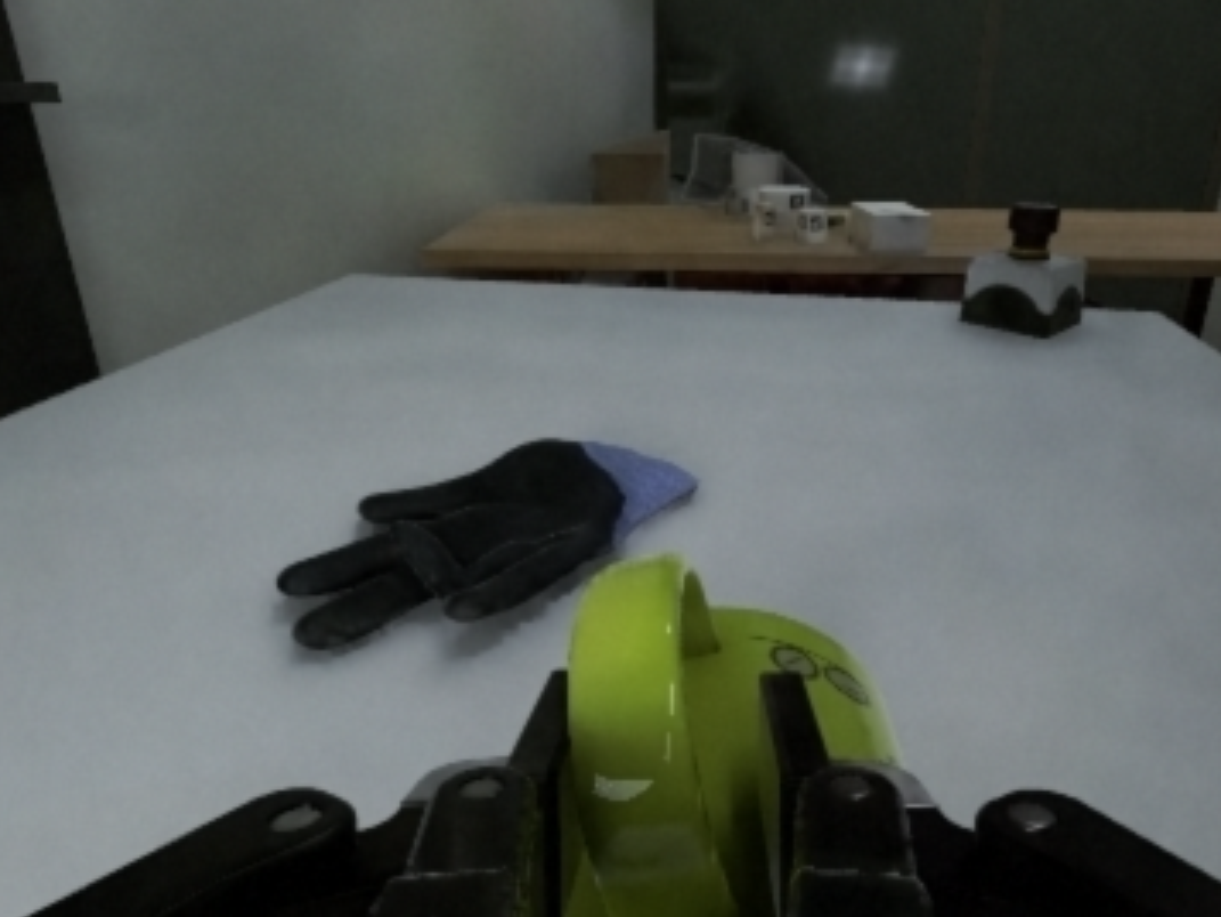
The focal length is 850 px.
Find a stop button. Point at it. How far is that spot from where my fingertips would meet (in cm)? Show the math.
Where the fingertips would meet: pixel (678, 730), depth: about 14.2 cm
Stop button: pixel (1003, 292), depth: about 71.3 cm
Ahead = object depth - fingertip depth = 71.3 - 14.2 = 57.1 cm
Right of the fingertips: about 25.6 cm
Down from the fingertips: about -15.7 cm
Distance = sqrt(ahead^2 + right^2 + down^2) = sqrt(57.1^2 + 25.6^2 + (-15.7)^2) = 64.5 cm
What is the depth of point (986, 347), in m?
0.677
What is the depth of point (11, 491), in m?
0.416
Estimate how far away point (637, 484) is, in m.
0.412
